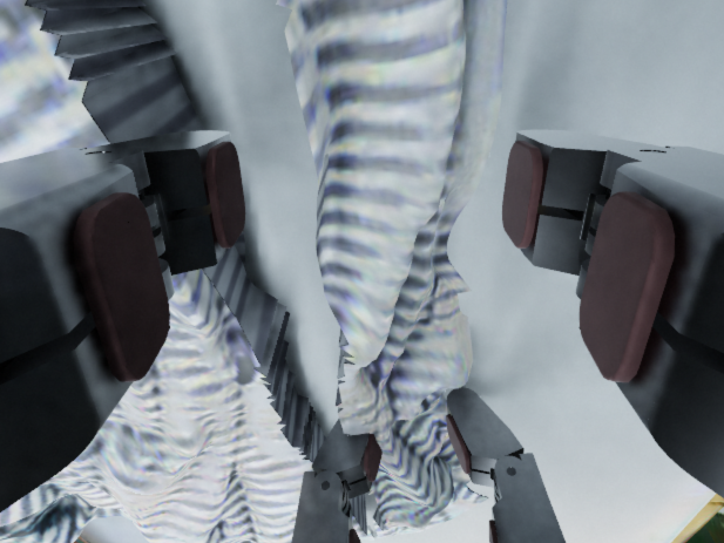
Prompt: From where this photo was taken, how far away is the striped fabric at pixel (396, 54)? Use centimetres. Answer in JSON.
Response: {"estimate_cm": 12.4}

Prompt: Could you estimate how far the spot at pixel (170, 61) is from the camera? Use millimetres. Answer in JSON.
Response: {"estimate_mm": 167}

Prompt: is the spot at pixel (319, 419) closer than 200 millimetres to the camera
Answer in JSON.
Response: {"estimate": false}

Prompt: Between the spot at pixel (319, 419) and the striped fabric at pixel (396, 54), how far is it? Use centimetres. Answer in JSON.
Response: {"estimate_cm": 26.5}

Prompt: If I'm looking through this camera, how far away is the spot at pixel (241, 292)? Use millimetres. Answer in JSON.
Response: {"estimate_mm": 220}

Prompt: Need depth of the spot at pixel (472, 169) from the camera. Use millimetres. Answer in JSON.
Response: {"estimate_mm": 190}

